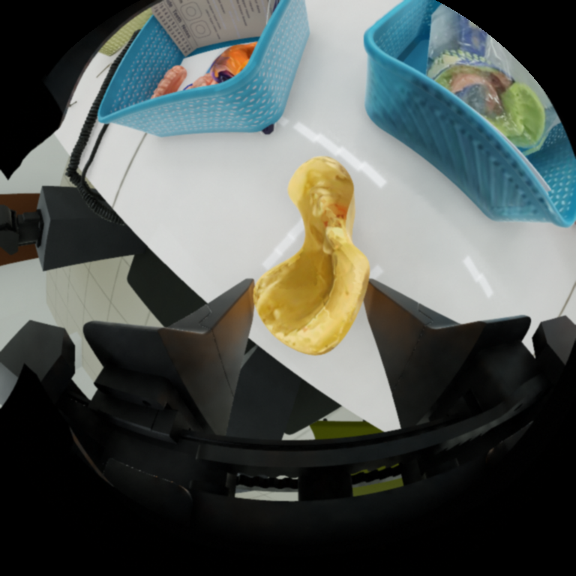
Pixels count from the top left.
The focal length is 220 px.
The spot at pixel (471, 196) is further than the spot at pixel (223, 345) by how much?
3.4 centimetres.
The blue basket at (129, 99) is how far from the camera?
10.8 centimetres.
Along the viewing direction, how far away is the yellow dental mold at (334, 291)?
8.8 centimetres.
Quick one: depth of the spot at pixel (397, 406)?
7.4 centimetres.
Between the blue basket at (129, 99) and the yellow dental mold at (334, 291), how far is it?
22.8 centimetres.
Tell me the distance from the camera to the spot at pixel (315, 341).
8.1 centimetres.
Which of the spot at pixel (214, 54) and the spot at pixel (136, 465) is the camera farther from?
The spot at pixel (214, 54).
